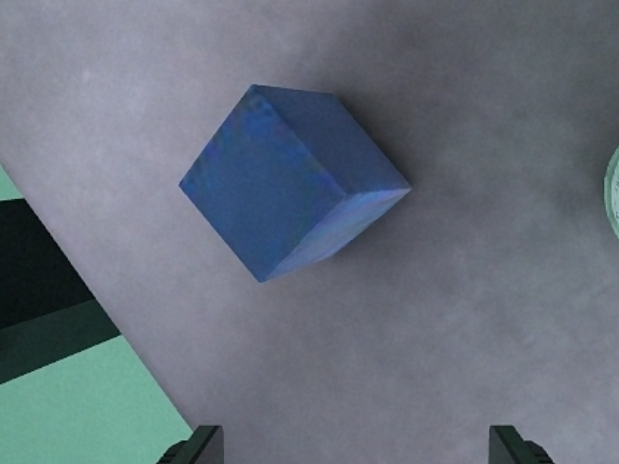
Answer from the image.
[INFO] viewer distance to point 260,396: 0.391 m
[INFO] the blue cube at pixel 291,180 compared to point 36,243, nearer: the blue cube at pixel 291,180
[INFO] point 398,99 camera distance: 0.306 m
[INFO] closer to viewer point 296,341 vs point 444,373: point 444,373
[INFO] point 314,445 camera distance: 0.375 m
